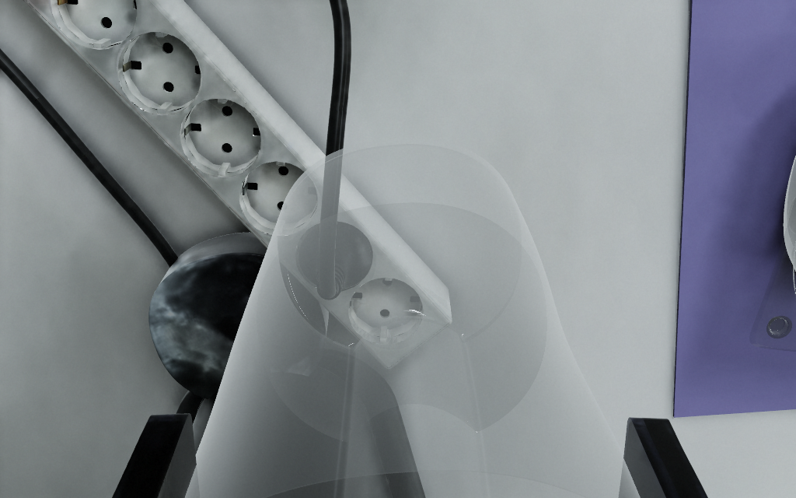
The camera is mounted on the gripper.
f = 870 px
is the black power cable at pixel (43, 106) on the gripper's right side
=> No
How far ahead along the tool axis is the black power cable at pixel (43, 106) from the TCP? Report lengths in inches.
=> About 11.6 inches
